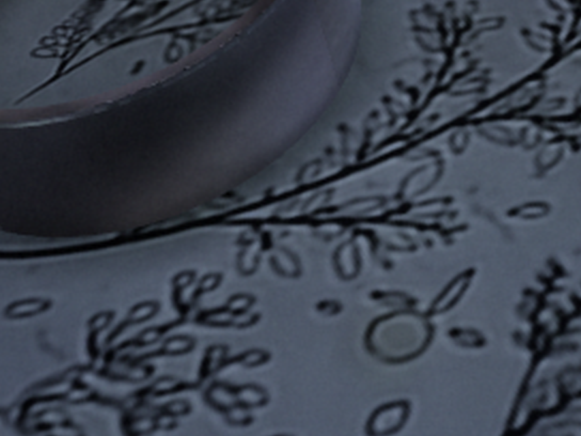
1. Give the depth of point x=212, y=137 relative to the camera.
approx. 249 mm
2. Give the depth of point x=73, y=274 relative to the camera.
approx. 254 mm
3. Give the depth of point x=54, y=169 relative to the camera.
approx. 247 mm
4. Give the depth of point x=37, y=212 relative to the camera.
approx. 256 mm
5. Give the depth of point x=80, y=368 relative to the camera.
approx. 241 mm
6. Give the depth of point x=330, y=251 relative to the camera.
approx. 245 mm
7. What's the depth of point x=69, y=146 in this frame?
approx. 244 mm
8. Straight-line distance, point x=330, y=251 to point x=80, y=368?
approx. 41 mm
